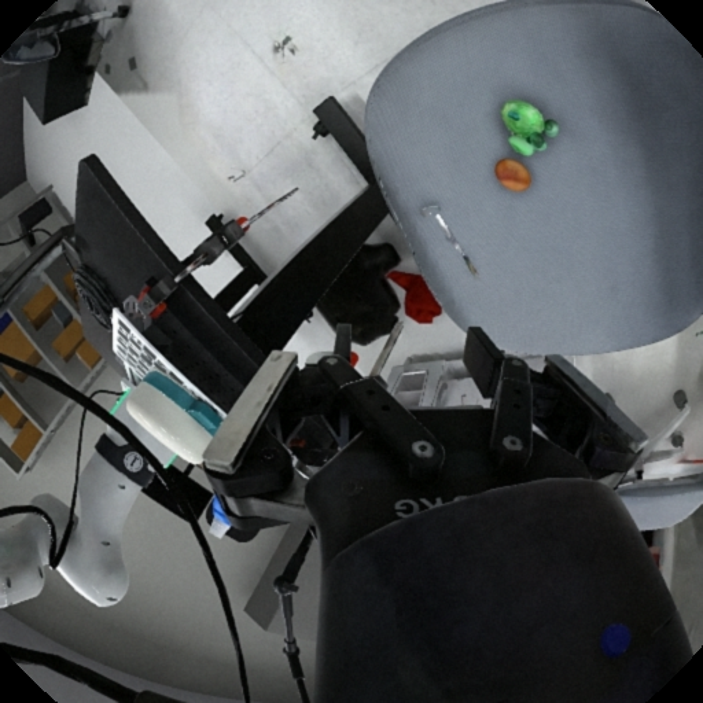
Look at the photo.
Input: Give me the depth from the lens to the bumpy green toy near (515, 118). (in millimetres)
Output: The camera sees the bumpy green toy near (515, 118) at a depth of 202 millimetres.
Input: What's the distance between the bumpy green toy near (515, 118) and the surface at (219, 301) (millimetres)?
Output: The Euclidean distance from the bumpy green toy near (515, 118) to the surface at (219, 301) measures 1130 millimetres.
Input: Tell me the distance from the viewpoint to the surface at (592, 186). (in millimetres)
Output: Looking through the camera, the surface at (592, 186) is about 241 millimetres away.
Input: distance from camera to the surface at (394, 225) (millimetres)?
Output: The surface at (394, 225) is at a depth of 975 millimetres.
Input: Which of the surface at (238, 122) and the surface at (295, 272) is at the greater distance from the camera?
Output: Of the surface at (238, 122) and the surface at (295, 272), the more distant from the viewpoint is the surface at (238, 122).
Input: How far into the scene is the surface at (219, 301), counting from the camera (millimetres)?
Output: The camera's distance to the surface at (219, 301) comes out to 1124 millimetres.
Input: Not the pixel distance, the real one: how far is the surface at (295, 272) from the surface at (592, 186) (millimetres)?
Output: The surface at (295, 272) and the surface at (592, 186) are 433 millimetres apart.
